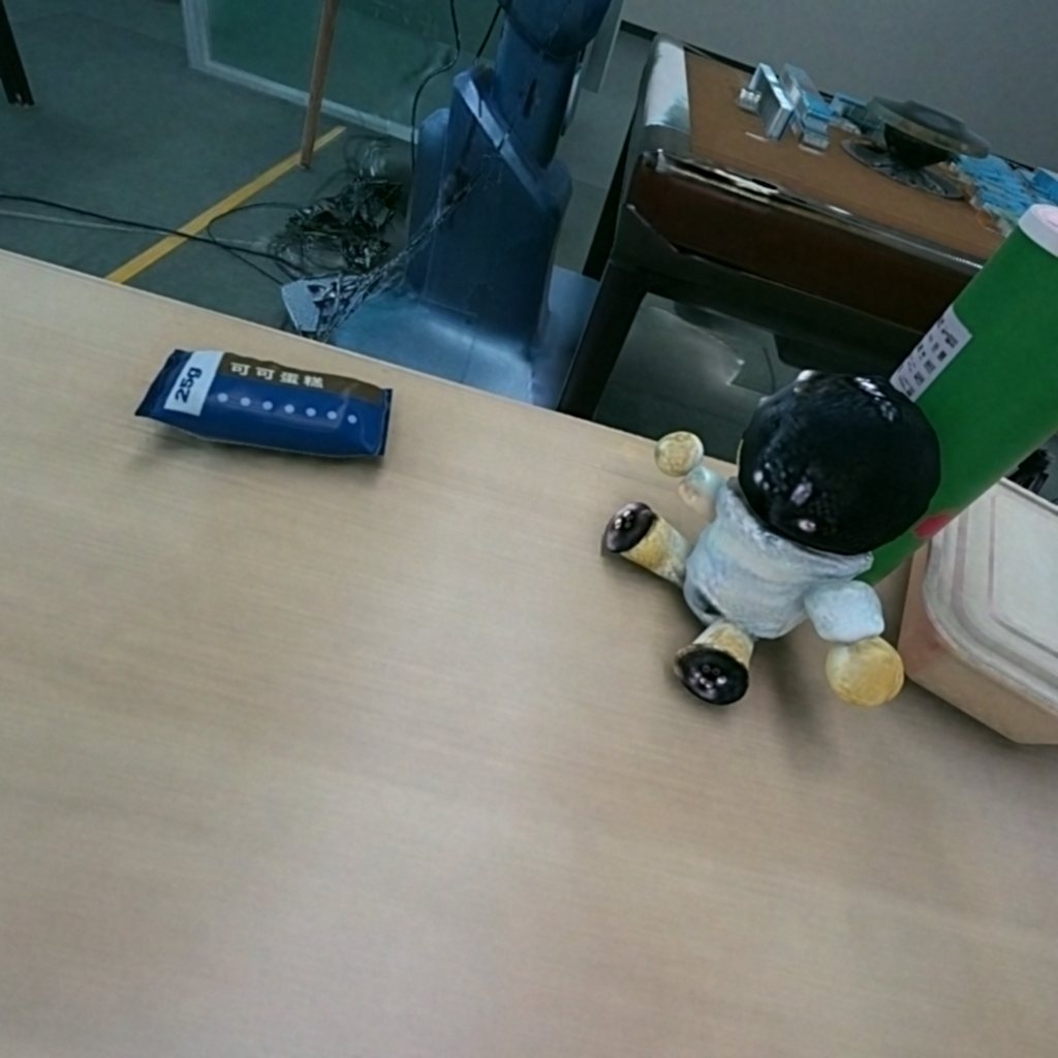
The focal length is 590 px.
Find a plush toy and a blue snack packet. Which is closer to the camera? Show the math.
Plush toy: pixel (867, 445), depth ≈ 22.4 cm
Blue snack packet: pixel (257, 393), depth ≈ 30.4 cm
Compare the depths: 22.4 < 30.4
Closer: plush toy
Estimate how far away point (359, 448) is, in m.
0.32
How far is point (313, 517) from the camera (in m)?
0.30
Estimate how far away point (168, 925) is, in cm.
18.8
